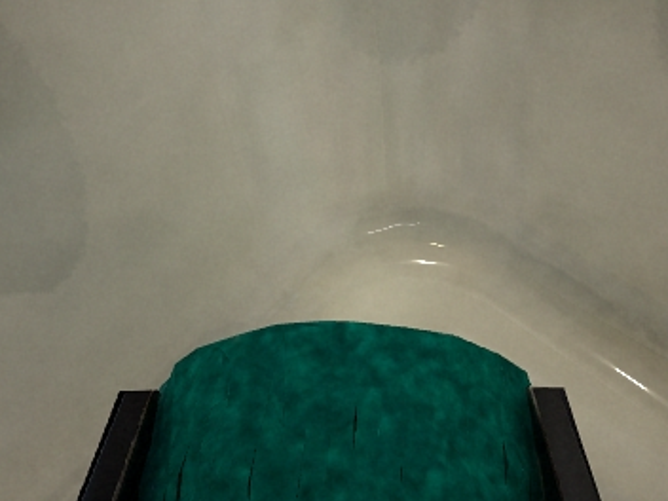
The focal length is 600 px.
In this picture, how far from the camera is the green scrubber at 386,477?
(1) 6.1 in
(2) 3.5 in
(2) 3.5 in
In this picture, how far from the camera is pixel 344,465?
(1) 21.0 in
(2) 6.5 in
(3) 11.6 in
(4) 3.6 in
(4) 3.6 in
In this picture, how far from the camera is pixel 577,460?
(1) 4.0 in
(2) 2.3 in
(1) 4.0 in
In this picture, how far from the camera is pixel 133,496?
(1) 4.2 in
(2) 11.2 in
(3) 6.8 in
(1) 4.2 in
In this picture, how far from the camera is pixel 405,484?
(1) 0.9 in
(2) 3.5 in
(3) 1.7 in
(2) 3.5 in
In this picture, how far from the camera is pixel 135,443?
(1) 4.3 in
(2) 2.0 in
(1) 4.3 in
